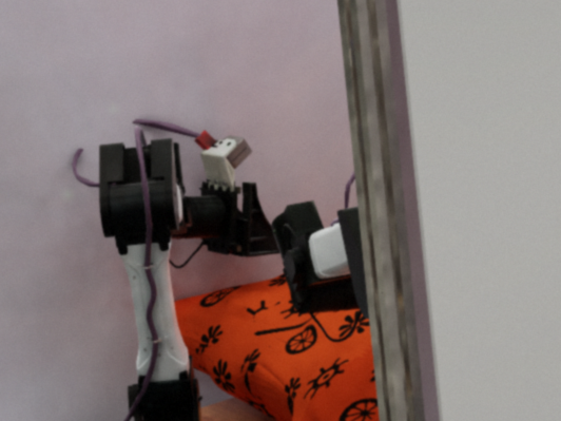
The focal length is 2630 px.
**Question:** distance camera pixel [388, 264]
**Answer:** Approx. 2.24 m

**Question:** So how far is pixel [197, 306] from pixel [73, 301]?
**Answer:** Approx. 0.17 m

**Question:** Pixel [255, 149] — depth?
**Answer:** Approx. 3.70 m

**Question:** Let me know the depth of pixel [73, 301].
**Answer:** Approx. 3.58 m

